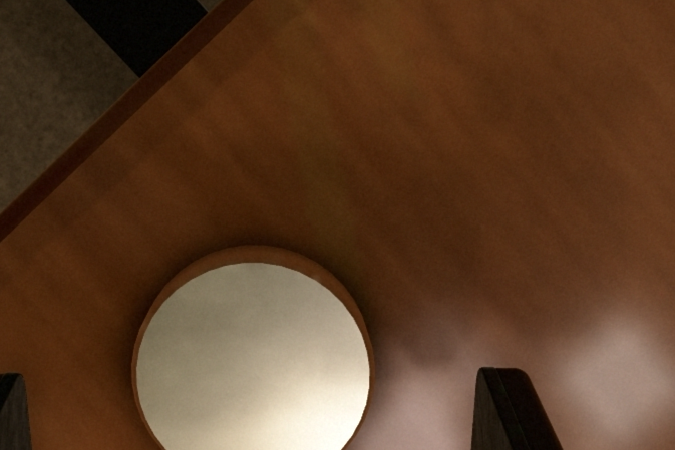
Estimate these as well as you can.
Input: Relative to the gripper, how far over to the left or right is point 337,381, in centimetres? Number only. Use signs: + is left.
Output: -1.3
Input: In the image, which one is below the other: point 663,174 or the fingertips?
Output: The fingertips.
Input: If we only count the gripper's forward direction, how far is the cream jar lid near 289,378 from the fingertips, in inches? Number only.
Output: 0.5
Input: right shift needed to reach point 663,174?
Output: Yes.
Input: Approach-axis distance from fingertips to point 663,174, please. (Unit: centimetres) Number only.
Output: 3.1
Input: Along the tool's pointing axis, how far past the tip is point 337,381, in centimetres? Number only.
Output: 1.4
